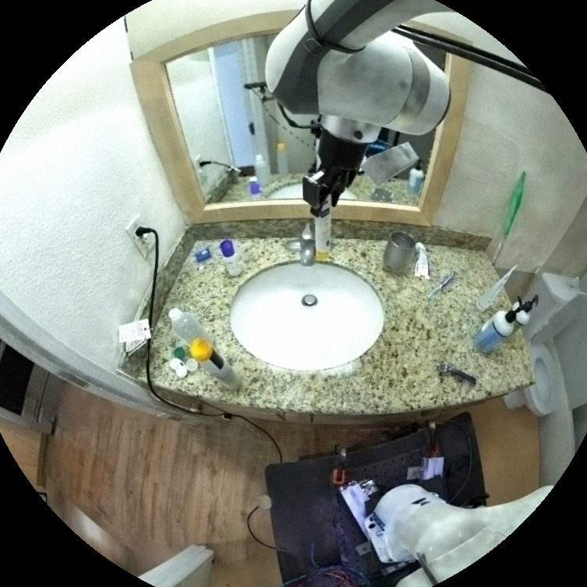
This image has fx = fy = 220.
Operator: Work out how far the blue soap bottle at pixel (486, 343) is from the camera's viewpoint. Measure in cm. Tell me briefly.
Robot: Estimated at 41.9 cm.
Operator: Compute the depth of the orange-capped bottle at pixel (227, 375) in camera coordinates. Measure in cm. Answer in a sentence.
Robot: It's about 39.7 cm away.
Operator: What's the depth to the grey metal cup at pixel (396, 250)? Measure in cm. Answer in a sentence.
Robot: It's roughly 55.6 cm from the lens.
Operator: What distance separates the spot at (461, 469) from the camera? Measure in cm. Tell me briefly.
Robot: Close to 35.0 cm.
